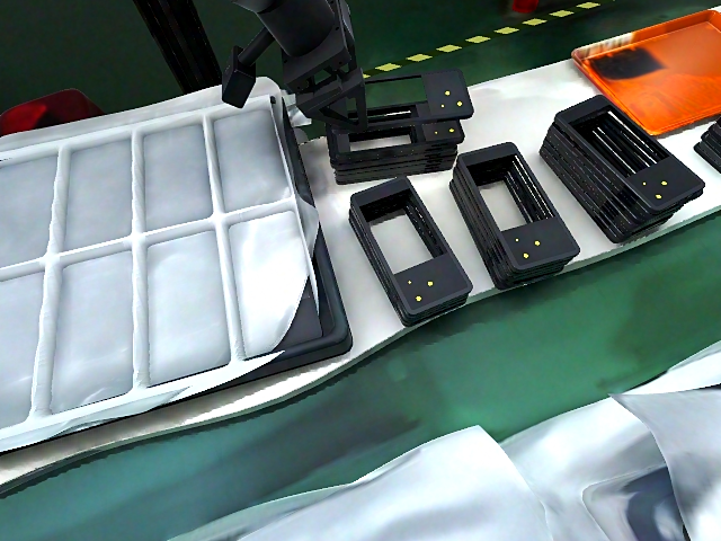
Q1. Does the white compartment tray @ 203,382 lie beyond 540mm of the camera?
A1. no

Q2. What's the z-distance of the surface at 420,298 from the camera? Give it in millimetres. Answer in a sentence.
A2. The distance from the camera to the surface at 420,298 is 376mm.

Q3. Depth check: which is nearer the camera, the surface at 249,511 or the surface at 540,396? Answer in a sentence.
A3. Of the surface at 249,511 and the surface at 540,396, the shallower in depth is the surface at 249,511.

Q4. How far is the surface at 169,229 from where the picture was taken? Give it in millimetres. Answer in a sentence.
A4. Relative to the camera, the surface at 169,229 sits at a depth of 426mm.

